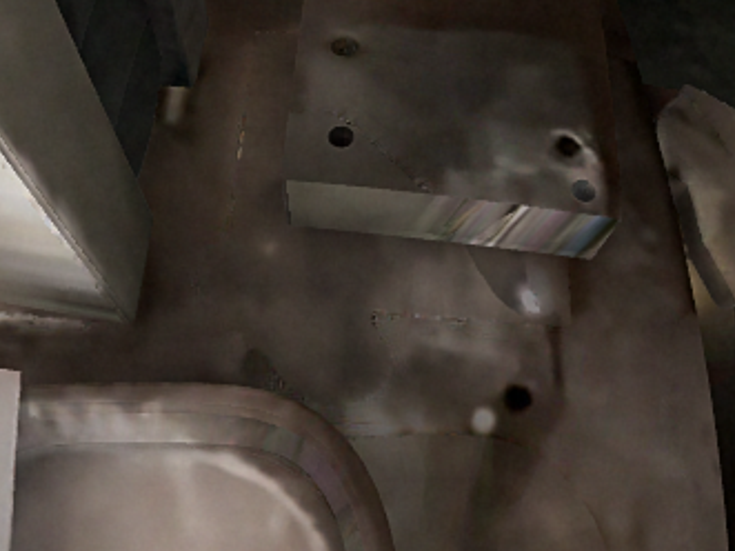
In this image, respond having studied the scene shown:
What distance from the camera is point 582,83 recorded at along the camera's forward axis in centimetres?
25.6

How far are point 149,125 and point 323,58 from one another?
0.070m

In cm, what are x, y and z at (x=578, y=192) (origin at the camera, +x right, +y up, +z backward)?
(7.2, 2.9, -24.7)

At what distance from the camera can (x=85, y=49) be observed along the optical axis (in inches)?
7.67

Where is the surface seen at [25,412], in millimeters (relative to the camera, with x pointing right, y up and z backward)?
(-94, -36, -187)

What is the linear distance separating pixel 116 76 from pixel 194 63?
0.210ft

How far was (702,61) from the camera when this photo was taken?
1.334m

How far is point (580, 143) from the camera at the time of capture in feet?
0.805

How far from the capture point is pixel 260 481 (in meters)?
0.205

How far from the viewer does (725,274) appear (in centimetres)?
29.2

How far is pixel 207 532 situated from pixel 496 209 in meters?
0.134

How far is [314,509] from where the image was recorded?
0.665 feet

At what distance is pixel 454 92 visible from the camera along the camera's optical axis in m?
0.251
